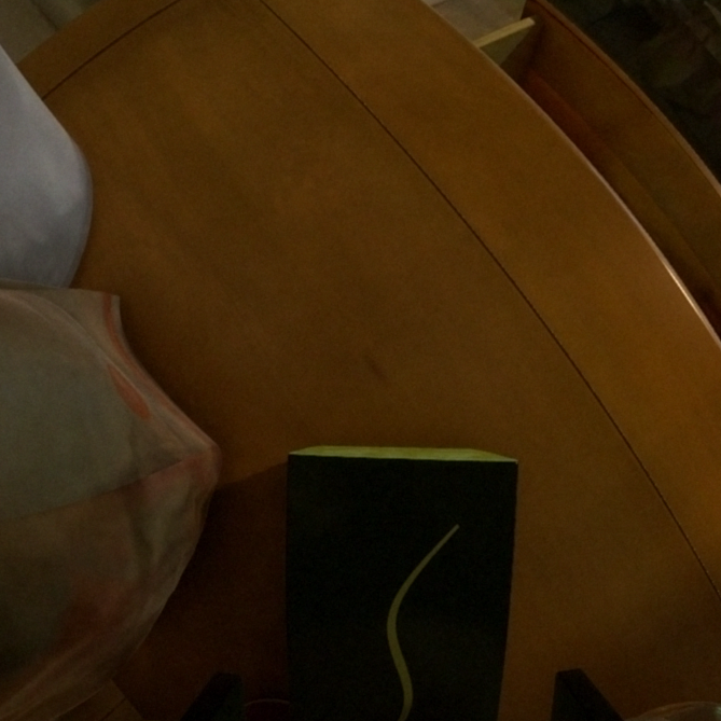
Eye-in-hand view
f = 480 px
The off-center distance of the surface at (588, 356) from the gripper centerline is 93 millimeters to the right.
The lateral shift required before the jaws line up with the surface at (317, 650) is 25 millimeters to the left.
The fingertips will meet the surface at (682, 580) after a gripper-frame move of 152 millimeters to the right, 10 millimeters down and 90 millimeters forward.
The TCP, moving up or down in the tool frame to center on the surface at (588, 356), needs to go 111 millimeters up.
